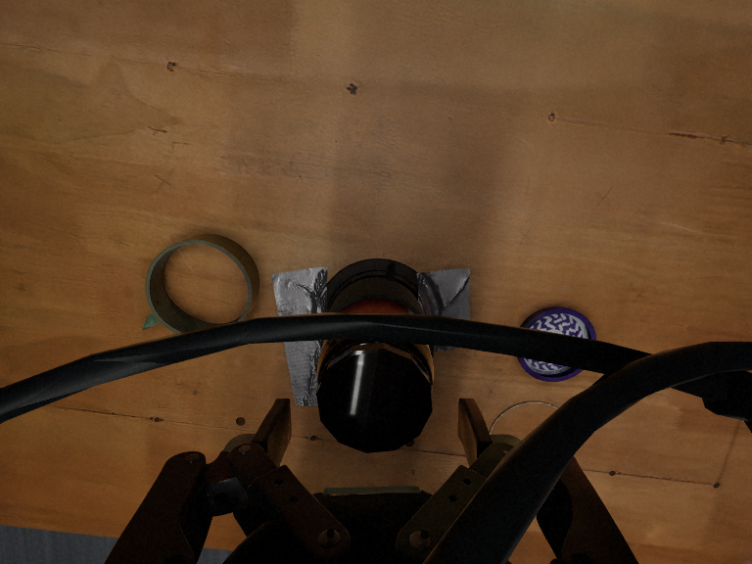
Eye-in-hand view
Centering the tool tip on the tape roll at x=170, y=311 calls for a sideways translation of 171 millimetres to the left.
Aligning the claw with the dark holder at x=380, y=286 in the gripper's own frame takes 3 millimetres to the right and 48 millimetres up.
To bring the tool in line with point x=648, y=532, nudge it right.
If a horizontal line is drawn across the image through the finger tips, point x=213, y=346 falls above it.
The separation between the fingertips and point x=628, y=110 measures 287 millimetres.
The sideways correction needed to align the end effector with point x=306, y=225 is 57 millimetres to the left.
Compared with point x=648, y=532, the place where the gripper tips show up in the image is higher.
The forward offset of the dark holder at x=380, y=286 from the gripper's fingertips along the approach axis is 81 millimetres.
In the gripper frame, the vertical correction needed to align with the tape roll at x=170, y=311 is 19 millimetres up.
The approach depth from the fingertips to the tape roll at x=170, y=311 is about 114 millimetres.
